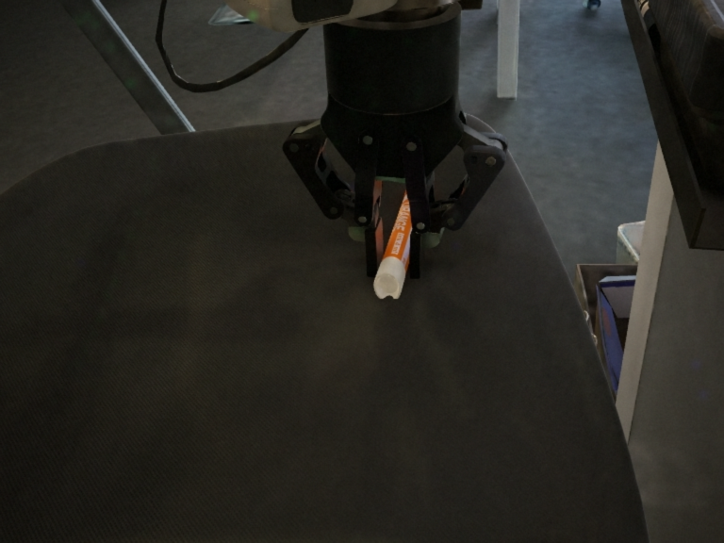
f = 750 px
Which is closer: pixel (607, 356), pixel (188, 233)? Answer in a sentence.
Pixel (188, 233) is nearer.

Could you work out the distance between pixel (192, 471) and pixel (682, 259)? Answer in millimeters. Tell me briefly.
Close to 443 mm.

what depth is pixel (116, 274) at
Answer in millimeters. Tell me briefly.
About 529 mm.

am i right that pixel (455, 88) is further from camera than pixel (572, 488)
Yep.

